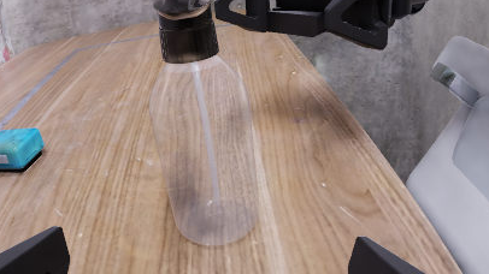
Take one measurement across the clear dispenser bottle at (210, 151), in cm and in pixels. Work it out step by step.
Actual size: about 5.7 cm
Edge pixels: (160, 160), (253, 144)
Size in the image = sqrt((253 - 160)^2 + (160 - 144)^2) = 94 px
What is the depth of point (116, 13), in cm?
105.2
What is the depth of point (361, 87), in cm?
122.1
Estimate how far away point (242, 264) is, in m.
0.241
